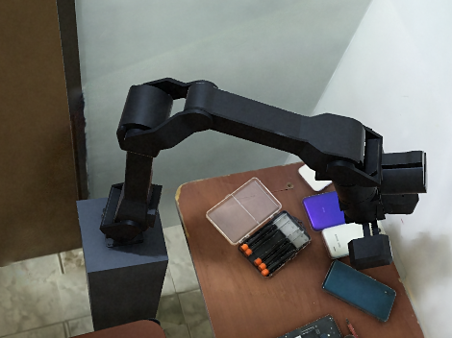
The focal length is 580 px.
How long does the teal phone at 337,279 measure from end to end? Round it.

14cm

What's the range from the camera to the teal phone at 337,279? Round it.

113cm

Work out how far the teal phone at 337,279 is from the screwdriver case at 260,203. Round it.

22cm

